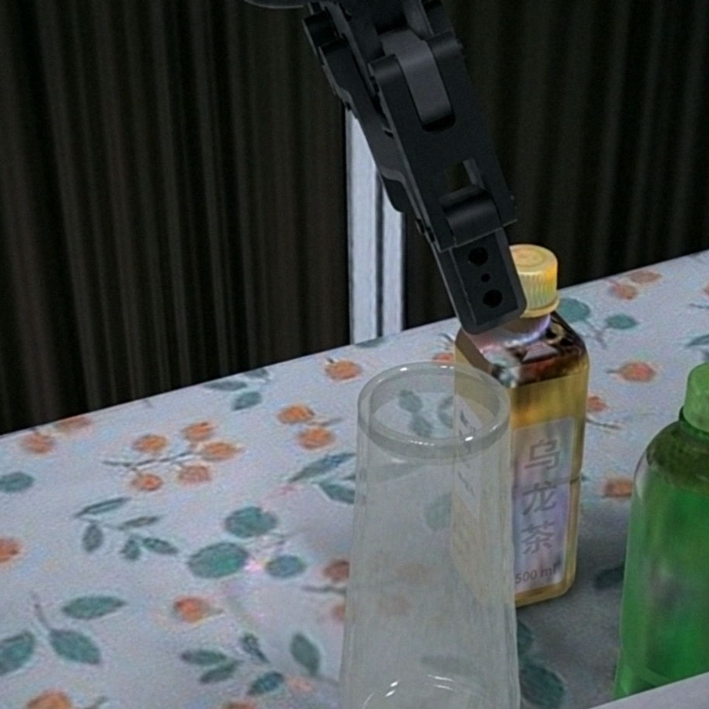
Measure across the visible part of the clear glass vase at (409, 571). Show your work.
Real span: about 7.2 cm
Endpoints: (349, 573), (513, 568)
Apparent span = sqrt((513 - 349)^2 + (573 - 568)^2) = 164 px
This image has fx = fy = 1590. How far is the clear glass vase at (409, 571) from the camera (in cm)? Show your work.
Depth = focal length * real span / apparent span = 1590 * 7.2 / 164 = 69.8 cm
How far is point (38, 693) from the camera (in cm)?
80.1
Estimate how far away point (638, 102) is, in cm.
153.1
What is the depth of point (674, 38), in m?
1.50
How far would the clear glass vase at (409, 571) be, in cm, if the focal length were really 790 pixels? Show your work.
Depth = focal length * real span / apparent span = 790 * 7.2 / 164 = 34.7 cm
